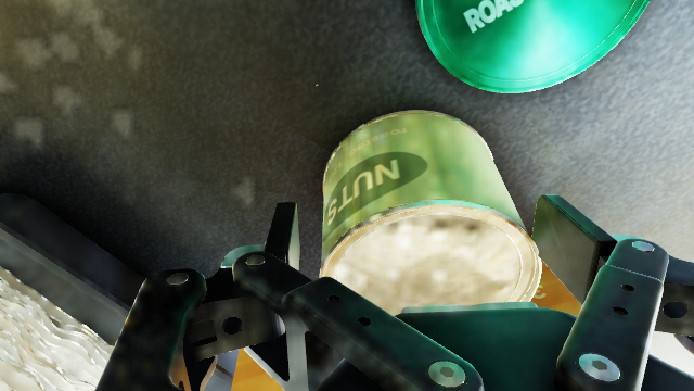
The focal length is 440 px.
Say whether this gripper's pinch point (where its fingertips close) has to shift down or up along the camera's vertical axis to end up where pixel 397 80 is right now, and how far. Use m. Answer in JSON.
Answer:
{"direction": "up", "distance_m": 0.052}

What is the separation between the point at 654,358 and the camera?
0.274 ft

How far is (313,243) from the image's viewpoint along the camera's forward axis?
9.70 inches

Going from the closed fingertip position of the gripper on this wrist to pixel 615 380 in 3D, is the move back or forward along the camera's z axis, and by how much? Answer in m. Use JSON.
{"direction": "back", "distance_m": 0.101}

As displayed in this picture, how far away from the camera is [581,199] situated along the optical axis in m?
0.229

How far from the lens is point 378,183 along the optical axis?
0.162m

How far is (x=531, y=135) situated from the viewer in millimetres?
204

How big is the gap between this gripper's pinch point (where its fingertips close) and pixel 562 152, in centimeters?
9.0

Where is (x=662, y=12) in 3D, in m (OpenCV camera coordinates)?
(0.121, -0.070, 0.171)

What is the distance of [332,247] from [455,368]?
0.089 metres

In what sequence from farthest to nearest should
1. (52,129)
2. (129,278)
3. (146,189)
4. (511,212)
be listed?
(129,278), (146,189), (52,129), (511,212)

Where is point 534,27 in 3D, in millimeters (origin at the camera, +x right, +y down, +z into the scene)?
(71, -63, 168)

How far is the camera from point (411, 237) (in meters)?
0.158

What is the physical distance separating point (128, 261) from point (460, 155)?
0.194 m

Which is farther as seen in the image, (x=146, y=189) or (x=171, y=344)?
(x=146, y=189)

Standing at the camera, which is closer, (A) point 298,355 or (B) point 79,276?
(A) point 298,355

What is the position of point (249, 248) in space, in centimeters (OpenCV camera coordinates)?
(-2.8, 1.5, 12.9)

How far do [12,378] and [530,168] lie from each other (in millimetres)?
261

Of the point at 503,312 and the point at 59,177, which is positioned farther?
the point at 59,177

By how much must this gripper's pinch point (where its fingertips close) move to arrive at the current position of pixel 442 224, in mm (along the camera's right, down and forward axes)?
(9, 6, -18)

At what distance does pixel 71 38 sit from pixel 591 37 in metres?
0.202

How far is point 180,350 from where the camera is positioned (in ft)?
0.296

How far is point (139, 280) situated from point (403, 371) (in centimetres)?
22.5

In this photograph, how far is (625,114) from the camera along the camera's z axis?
0.198m

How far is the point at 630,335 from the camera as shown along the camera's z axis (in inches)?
3.12

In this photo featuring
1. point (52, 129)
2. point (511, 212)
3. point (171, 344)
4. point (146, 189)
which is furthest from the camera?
point (146, 189)

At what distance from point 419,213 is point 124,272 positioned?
0.183 metres
